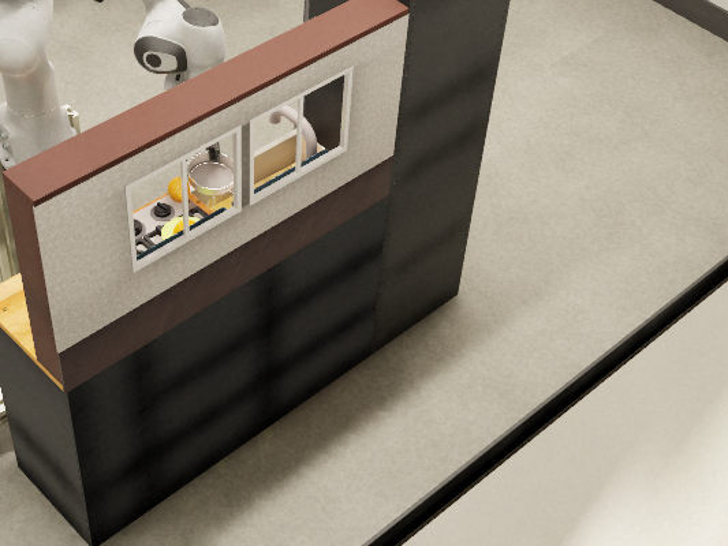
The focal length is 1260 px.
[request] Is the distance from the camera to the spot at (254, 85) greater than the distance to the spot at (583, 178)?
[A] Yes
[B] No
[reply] [B]
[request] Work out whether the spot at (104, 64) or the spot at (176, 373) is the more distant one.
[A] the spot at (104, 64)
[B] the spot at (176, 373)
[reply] [A]
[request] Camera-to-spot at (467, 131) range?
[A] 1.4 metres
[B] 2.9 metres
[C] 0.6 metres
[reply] [B]
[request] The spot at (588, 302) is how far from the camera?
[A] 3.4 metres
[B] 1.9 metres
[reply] [A]
